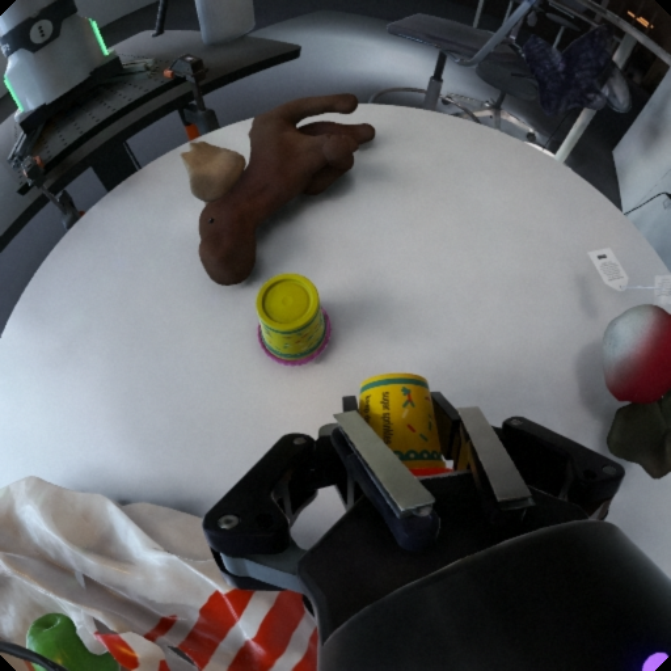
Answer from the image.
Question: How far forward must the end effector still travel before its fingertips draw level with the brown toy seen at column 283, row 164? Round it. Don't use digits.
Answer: ten centimetres

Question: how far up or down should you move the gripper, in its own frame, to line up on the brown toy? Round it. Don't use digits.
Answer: sixteen centimetres up

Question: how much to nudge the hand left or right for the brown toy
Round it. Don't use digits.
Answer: seven centimetres left

